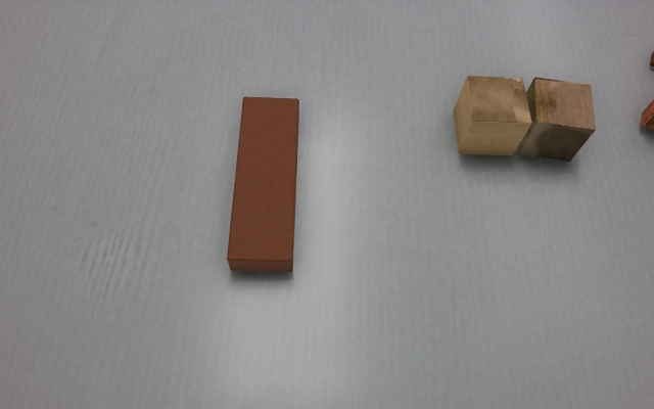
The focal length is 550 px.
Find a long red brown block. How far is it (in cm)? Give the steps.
Position in the image: (274, 240)
Edges: (234, 183), (296, 185)
Size in pixels = √((296 − 234)² + (185 − 183)²) = 62 px
True size ≈ 2.9 cm
Depth = focal length × true size ÷ size in pixels = 550 × 2.9 ÷ 62 = 25.7 cm
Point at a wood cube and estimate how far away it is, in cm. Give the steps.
Position in the image: (482, 115)
Edges: (492, 76), (492, 155)
Size in pixels = 155 − 76 = 79 px
True size ≈ 4.0 cm
Depth = focal length × true size ÷ size in pixels = 550 × 4.0 ÷ 79 = 27.8 cm
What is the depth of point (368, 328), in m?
0.24
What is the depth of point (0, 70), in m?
0.30
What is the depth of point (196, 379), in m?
0.23
